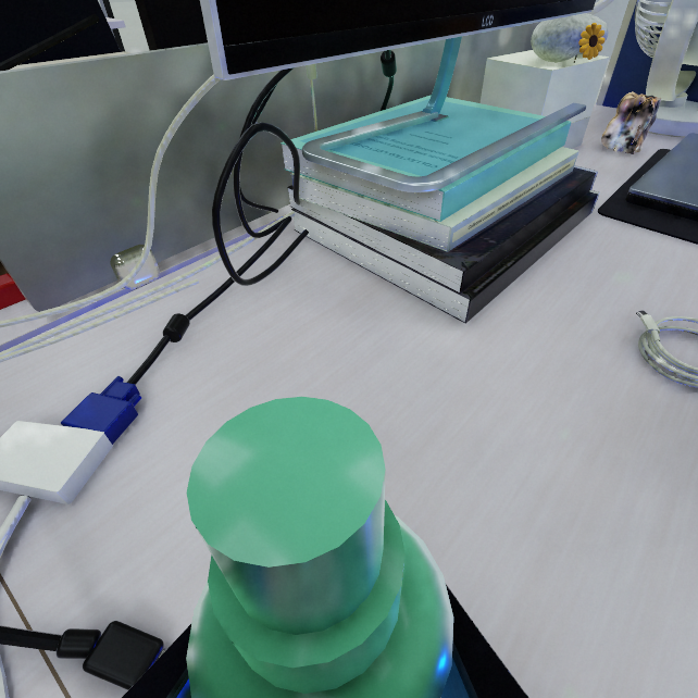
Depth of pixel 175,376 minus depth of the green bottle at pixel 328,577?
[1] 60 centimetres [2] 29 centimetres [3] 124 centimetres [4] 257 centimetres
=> [2]
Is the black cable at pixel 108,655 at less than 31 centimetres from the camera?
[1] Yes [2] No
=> [1]
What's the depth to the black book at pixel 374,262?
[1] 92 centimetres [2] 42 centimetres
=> [2]
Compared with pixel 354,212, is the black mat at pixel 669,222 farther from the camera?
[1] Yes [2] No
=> [1]
